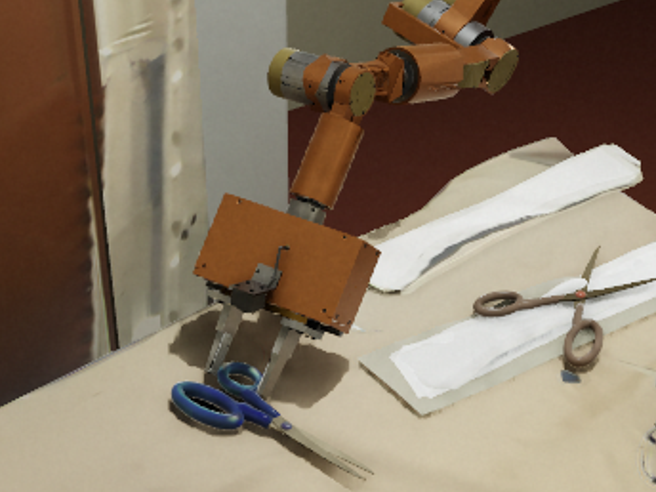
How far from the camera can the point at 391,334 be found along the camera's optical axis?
1.434 meters

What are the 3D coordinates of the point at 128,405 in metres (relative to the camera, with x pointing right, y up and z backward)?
(-0.183, -0.146, -1.343)

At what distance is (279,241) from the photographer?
134.4 cm

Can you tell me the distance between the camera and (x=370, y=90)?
1384 millimetres

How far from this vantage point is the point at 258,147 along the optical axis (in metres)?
2.480

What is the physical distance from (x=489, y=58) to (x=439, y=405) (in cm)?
45.5

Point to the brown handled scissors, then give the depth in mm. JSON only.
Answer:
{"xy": [580, 361], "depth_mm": 1372}

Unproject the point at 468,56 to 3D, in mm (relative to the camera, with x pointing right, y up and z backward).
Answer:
(153, 206, -1596)

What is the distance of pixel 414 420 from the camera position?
132.0cm

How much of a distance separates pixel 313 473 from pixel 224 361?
0.185 meters

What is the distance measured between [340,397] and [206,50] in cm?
109.3

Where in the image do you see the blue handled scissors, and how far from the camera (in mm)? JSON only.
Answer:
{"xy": [218, 420], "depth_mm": 1300}

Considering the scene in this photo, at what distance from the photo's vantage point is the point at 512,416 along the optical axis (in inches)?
52.11

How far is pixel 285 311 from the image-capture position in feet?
4.357

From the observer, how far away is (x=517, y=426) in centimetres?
131.2
